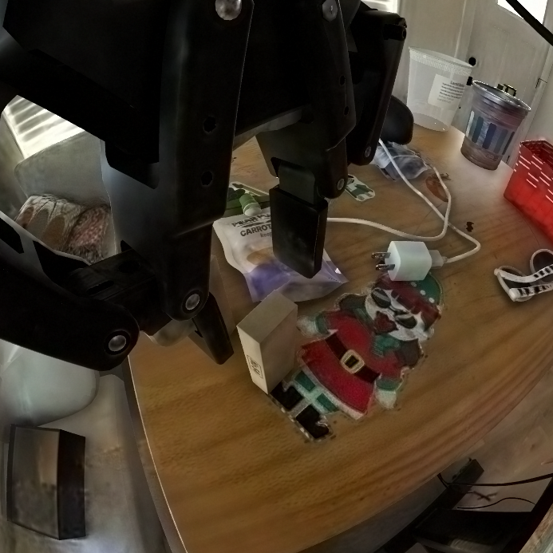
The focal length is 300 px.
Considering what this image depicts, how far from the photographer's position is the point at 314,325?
207mm

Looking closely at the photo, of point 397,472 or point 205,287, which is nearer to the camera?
point 205,287

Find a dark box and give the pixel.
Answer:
(52, 477)

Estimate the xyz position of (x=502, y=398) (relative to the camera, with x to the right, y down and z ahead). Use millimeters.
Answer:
(170, 84, 163)

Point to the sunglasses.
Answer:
(514, 279)

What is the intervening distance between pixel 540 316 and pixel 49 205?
1.466m

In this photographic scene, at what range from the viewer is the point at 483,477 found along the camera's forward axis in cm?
79.1

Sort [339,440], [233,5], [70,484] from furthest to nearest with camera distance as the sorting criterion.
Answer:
1. [70,484]
2. [339,440]
3. [233,5]

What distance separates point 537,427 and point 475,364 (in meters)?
1.423

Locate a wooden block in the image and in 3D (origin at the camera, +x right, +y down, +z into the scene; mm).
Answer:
(269,331), at (-3, 23, 122)

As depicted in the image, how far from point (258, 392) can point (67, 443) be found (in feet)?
2.430

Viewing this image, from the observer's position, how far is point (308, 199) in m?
0.099

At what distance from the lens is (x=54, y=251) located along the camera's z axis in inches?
2.12

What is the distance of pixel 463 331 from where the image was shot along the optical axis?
0.200 meters

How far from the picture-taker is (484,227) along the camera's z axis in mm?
279

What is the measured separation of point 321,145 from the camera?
7.3 centimetres

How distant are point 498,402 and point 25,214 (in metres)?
1.433

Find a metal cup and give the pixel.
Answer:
(506, 110)

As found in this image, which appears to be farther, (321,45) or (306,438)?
(306,438)

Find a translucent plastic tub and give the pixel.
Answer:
(434, 93)

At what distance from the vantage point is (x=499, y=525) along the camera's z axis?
35.7 centimetres

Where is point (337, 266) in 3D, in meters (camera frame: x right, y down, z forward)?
(0.050, -0.008, 0.240)
